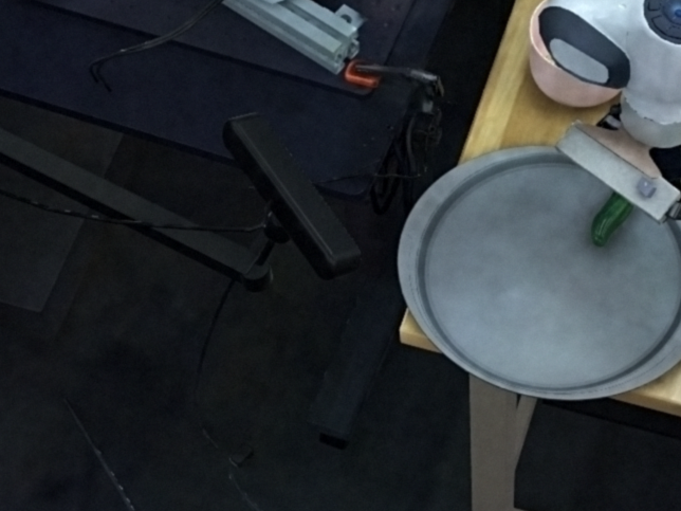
depth reading for the small green chili pepper at (604, 223) = 2.1 metres
depth to pixel (576, 272) = 2.1 metres
pixel (672, 272) distance to camera = 2.1 metres
depth at pixel (563, 221) = 2.1 metres
pixel (454, 339) to the small green chili pepper at (604, 223) dist = 0.2 metres
pixel (454, 339) distance from lens = 2.1 metres
